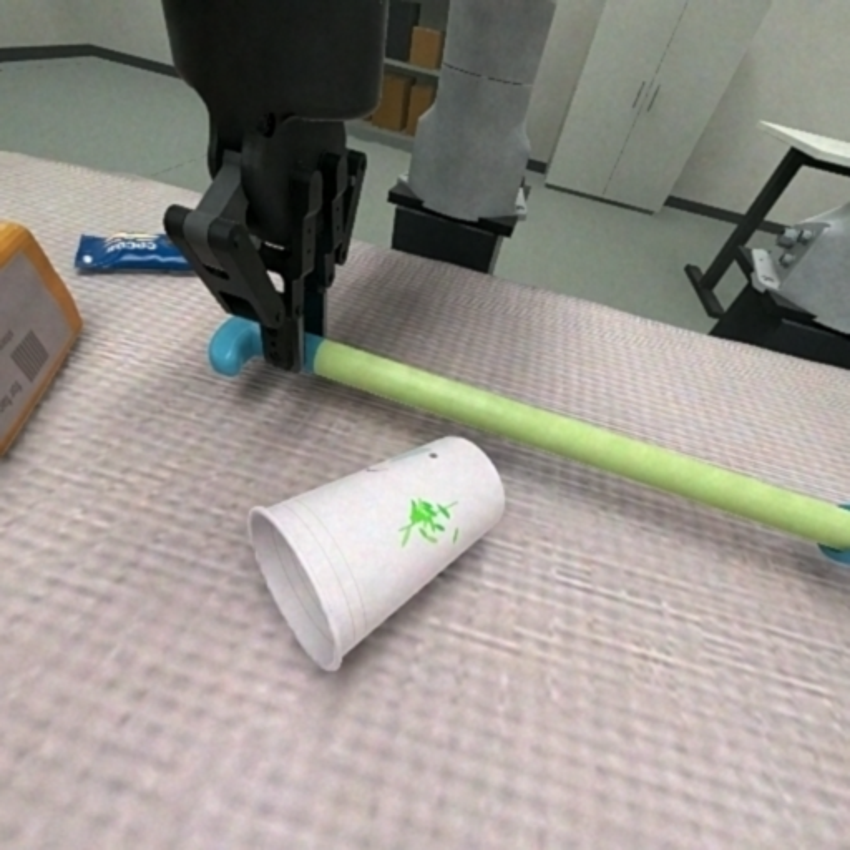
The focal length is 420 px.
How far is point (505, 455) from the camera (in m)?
0.273
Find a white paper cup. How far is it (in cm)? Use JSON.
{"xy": [354, 585], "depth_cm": 14.3}
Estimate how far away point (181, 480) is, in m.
0.221
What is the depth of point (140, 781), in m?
0.141
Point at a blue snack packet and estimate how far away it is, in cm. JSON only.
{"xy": [123, 254], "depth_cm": 33.3}
